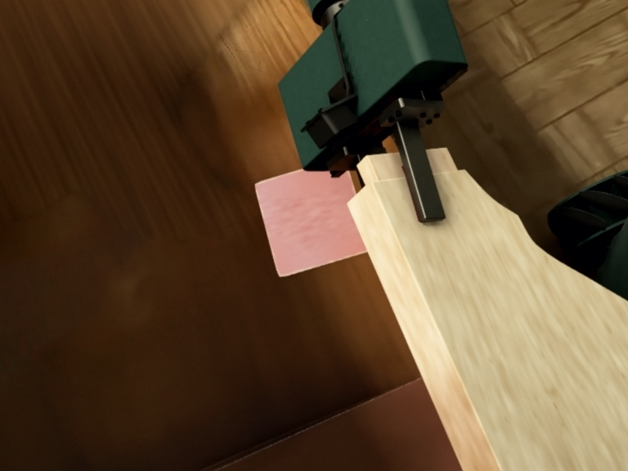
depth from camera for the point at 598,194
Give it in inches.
About 36.3 in.
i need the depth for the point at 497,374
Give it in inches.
About 17.6 in.
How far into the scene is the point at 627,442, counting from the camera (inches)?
About 18.6 in.
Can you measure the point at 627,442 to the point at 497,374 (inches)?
About 4.1 in.
